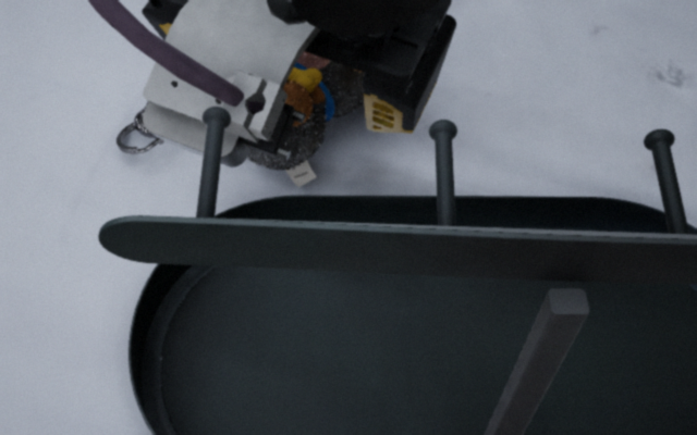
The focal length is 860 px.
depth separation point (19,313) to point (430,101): 3.3 in
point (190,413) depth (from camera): 15.3 in
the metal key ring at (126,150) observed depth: 17.9 in
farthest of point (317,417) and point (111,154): point (111,154)
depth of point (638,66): 20.5 in
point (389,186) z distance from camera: 18.3 in
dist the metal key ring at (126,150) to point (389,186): 5.6 in
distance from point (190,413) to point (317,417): 2.3 in
